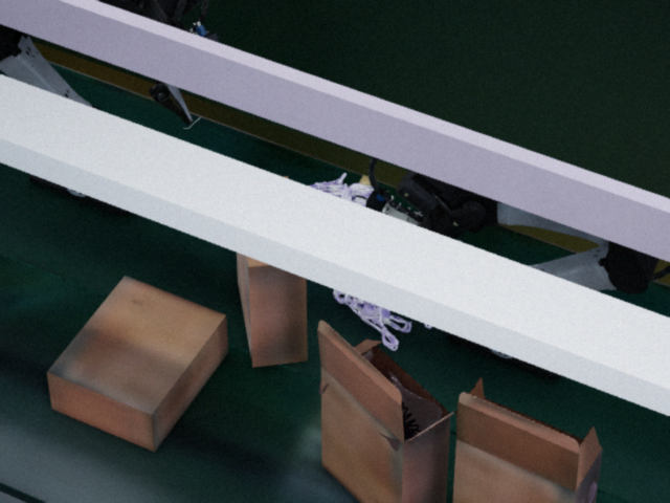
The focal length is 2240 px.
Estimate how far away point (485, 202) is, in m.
3.362
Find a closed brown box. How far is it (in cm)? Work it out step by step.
Position in the image: (108, 370)
Opposite edges: (91, 425), (184, 298)
Apparent span = sqrt((184 - 91)^2 + (425 - 298)^2) = 157 px
Actual span ≈ 25.3 cm
Depth = focal length * actual span / apparent span = 2240 * 25.3 / 157 = 361.0 cm
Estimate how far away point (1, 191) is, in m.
3.873
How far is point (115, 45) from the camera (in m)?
3.307
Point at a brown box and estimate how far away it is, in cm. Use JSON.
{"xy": [355, 403], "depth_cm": 325.6}
